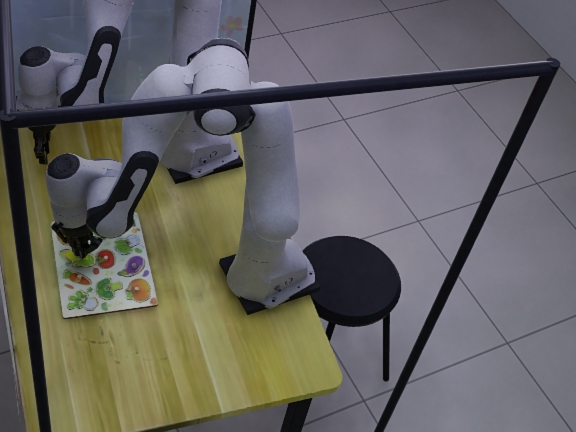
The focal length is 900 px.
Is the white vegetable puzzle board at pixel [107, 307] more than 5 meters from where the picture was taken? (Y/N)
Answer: N.
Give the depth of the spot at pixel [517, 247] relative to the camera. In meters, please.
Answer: 3.49
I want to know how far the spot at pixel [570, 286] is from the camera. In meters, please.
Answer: 3.40
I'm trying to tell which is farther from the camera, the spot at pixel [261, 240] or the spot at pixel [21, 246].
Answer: spot at pixel [261, 240]
